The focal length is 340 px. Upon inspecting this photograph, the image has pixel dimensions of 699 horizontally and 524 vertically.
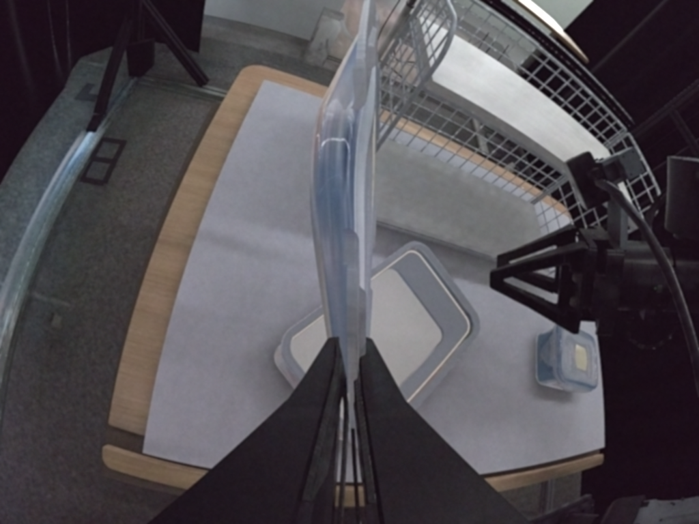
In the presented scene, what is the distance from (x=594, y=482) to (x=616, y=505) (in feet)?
4.136

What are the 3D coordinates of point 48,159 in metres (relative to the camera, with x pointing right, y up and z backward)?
(-0.990, 0.336, -0.778)

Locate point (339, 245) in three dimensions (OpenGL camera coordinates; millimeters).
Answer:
(-2, 4, -74)

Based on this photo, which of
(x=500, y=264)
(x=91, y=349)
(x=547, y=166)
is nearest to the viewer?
(x=500, y=264)

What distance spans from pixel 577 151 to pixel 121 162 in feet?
3.824

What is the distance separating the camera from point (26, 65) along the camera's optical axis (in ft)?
1.857

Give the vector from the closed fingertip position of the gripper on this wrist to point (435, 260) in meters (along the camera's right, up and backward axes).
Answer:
(0.092, 0.028, -0.255)

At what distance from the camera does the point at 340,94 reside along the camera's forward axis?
7.8 centimetres

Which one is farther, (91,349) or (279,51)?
(279,51)

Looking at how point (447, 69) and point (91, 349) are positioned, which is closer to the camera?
point (447, 69)

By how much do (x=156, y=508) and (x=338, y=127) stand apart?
3.094 feet

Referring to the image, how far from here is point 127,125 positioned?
946mm

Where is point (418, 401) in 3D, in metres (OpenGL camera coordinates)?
(0.060, -0.122, -0.277)

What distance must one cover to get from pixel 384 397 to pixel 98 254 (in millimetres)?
999

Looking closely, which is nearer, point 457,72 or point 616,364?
point 457,72

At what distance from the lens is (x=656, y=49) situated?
2.924 ft

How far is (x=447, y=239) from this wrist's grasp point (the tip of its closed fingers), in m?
0.375

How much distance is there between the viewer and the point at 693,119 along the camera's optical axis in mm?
905

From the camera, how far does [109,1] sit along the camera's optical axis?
0.789 meters

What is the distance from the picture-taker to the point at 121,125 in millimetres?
938

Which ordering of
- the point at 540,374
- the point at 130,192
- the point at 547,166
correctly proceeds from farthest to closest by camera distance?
the point at 547,166
the point at 130,192
the point at 540,374

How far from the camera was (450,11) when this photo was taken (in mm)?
214

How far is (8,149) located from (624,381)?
2455mm

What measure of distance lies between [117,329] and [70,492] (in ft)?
1.518

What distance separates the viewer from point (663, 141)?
1.080 metres

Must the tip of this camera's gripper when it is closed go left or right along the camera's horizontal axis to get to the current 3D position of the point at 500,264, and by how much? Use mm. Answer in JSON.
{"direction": "right", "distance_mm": 140}

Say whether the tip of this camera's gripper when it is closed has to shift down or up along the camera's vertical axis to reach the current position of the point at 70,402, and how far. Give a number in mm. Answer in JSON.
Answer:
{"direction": "down", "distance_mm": 322}
